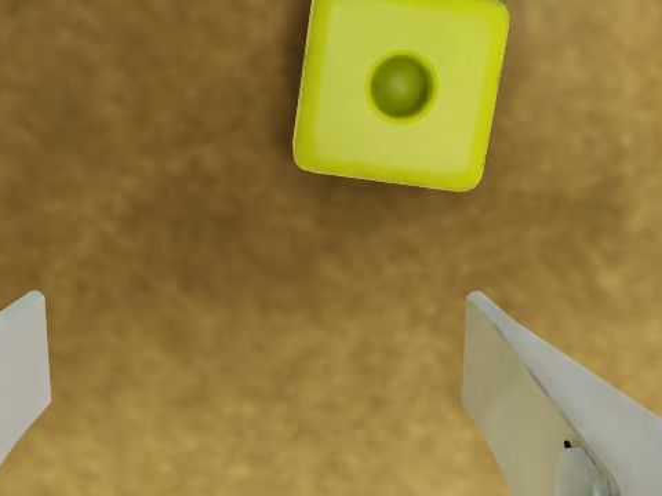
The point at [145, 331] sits 20.5 cm from the camera.
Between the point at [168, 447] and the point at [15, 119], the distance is 8.2 cm.
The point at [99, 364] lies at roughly 20.6 cm from the camera.
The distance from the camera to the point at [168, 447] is 21.1 cm.
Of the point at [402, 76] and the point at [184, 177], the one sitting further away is the point at [184, 177].
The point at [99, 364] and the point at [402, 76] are 9.5 cm apart.
